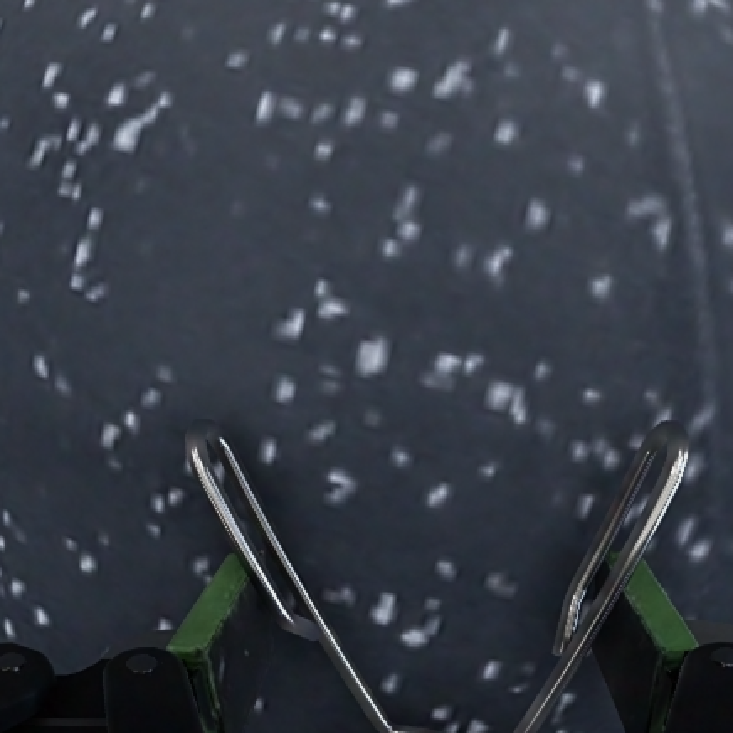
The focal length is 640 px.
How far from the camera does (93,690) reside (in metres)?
0.078

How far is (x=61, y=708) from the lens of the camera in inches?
2.87

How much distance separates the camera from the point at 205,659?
0.085 metres

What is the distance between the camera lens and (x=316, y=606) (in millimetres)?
125

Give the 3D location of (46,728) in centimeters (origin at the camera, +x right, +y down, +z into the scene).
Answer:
(-4.4, 5.0, 7.0)

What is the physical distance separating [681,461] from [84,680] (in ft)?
0.324

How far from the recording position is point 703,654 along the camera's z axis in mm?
73

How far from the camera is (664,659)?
0.259 feet

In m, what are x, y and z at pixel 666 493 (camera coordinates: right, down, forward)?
(0.049, 0.022, 0.095)

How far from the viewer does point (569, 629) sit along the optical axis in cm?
11.0

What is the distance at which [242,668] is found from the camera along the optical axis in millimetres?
101

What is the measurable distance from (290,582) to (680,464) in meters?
0.078

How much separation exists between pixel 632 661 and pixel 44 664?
8.9 centimetres

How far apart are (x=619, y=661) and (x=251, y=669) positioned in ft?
0.213

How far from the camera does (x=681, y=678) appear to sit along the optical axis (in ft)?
0.228

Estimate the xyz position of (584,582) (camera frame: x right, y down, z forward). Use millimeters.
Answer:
(41, 42, 112)
